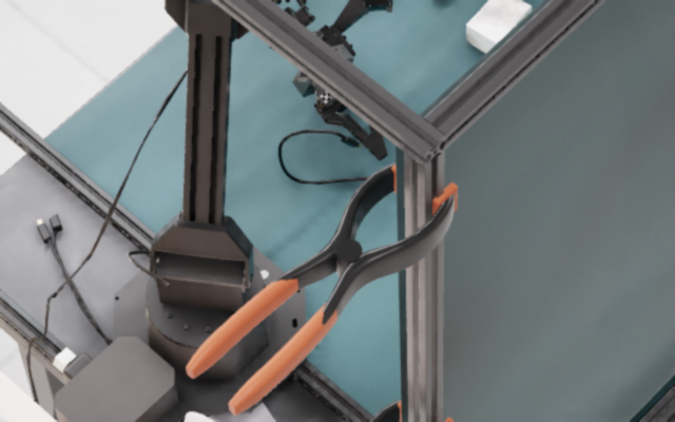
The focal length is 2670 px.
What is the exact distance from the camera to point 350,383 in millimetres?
2819

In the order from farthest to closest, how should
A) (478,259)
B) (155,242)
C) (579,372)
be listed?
(155,242)
(579,372)
(478,259)

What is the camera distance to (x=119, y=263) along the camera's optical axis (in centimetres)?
290.7

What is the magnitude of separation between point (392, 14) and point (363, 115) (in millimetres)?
1270

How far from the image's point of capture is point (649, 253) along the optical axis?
240.9 centimetres

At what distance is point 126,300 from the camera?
2836 mm

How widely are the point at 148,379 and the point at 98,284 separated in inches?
7.63

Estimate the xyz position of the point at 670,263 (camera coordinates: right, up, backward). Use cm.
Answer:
(30.9, -4.8, -248.0)

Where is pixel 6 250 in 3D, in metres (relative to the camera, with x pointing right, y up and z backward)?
(-0.361, -0.043, -2.919)

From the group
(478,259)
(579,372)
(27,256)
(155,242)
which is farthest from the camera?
(27,256)

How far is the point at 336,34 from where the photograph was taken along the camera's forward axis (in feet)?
9.538

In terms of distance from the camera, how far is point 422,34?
3.044 m

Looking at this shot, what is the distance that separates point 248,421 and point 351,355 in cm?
13.5

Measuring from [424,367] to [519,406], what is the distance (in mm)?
373

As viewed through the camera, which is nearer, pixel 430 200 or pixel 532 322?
pixel 430 200

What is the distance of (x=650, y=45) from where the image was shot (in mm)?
2067

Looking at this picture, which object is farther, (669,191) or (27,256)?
(27,256)

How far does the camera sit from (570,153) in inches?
81.86

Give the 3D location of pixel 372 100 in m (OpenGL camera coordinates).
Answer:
(0.024, 0.074, -1.797)

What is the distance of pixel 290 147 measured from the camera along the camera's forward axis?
9.754ft

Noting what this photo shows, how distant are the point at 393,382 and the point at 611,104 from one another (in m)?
0.799

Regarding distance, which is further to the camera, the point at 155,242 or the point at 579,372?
the point at 155,242

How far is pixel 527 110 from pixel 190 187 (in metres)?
0.766
